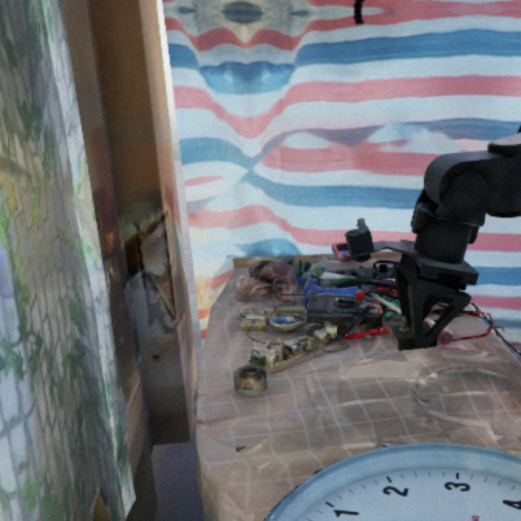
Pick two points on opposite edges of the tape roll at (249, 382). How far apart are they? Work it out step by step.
True size ≈ 4.2 cm
Edge pixels: (233, 380), (266, 380)
Apparent size = 266 − 233 = 33 px
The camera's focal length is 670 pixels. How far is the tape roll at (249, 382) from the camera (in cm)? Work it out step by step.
Distance = focal length × true size ÷ apparent size = 670 × 4.2 ÷ 33 = 85.3 cm
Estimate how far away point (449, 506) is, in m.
0.556
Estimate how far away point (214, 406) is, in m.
0.817
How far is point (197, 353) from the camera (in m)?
2.109
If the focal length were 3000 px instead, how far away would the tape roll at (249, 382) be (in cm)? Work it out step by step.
Distance = focal length × true size ÷ apparent size = 3000 × 4.2 ÷ 33 = 381.8 cm
